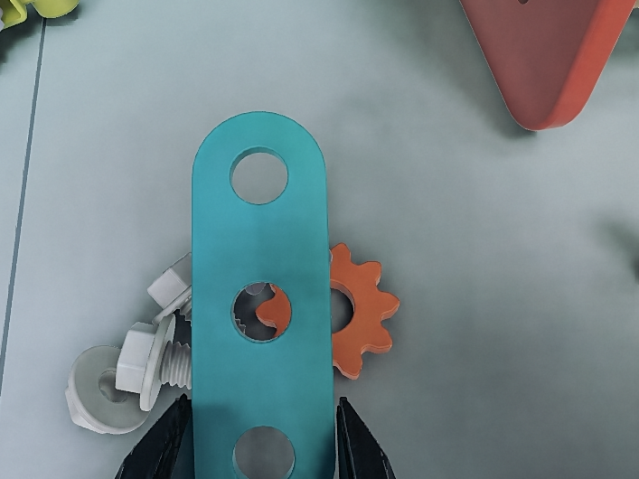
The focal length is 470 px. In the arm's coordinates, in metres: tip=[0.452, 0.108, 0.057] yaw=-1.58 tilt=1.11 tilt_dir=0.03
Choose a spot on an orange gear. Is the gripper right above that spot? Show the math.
Orange gear: at (349, 353)
Spot straight below the gripper: (285, 421)
Gap right in the image ≈ 0.025 m
Gap up in the image ≈ 0.021 m
Image right, in the arm's axes = (cos(yaw), sin(yaw)) = (cos(-1.58), sin(-1.58)) = (-0.009, -1.000)
Image up, in the arm's axes = (-sin(yaw), cos(yaw)) = (1.000, -0.009)
Move = gap right × image right + gap up × image up = 0.025 × (-0.009, -1.000) + 0.021 × (1.000, -0.009) = (0.021, -0.025) m
Goal = tip + move = (0.452, 0.108) + (0.021, -0.025) = (0.473, 0.083) m
Distance to move = √(0.021² + (-0.025)²) = 0.033 m
Lined up (within 0.02 m)? 0.033 ≥ 0.02, so no
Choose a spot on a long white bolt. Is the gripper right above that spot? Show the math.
Long white bolt: at (162, 361)
Spot straight below the gripper: (285, 421)
Gap right in the image ≈ -0.040 m
Gap up in the image ≈ 0.018 m
Image right, in the arm's axes = (cos(yaw), sin(yaw)) = (cos(-1.58), sin(-1.58)) = (-0.009, -1.000)
Image up, in the arm's axes = (-sin(yaw), cos(yaw)) = (1.000, -0.009)
Move = gap right × image right + gap up × image up = -0.040 × (-0.009, -1.000) + 0.018 × (1.000, -0.009) = (0.018, 0.040) m
Goal = tip + move = (0.452, 0.108) + (0.018, 0.040) = (0.470, 0.148) m
Distance to move = √(0.018² + 0.040²) = 0.044 m
Lined up (within 0.02 m)? 0.044 ≥ 0.02, so no
